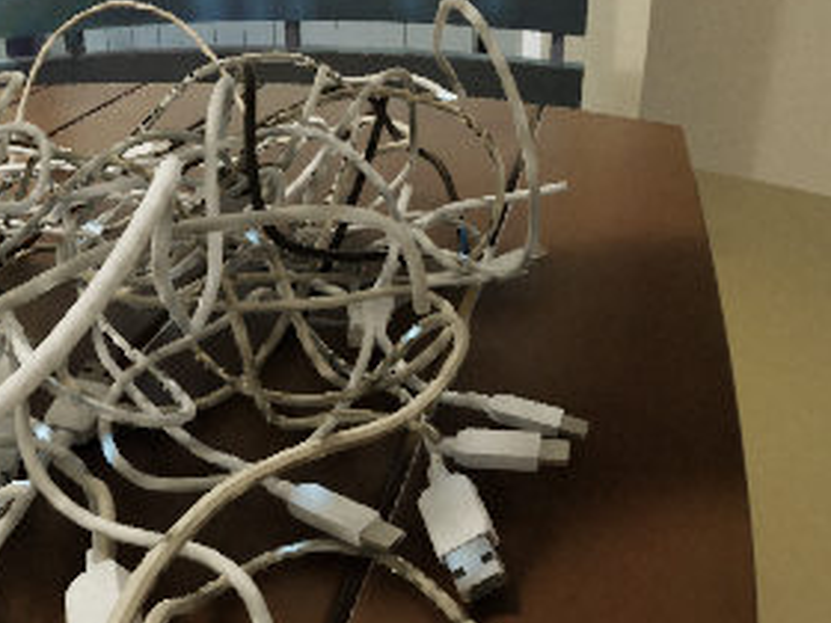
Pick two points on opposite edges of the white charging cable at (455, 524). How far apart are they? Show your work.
True span ~ 1.2 cm
Endpoints: (430, 536), (486, 511)
Span in pixels = sqrt((486 - 430)**2 + (536 - 511)**2) = 61 px
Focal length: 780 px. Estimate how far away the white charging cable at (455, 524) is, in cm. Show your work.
Distance = focal length * true span / span in pixels = 780 * 1.2 / 61 = 15.3 cm
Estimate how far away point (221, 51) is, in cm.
119.1
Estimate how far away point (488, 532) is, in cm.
14.2
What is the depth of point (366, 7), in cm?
108.7
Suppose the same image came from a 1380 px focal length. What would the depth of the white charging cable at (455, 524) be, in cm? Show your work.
Distance = focal length * true span / span in pixels = 1380 * 1.2 / 61 = 27.1 cm
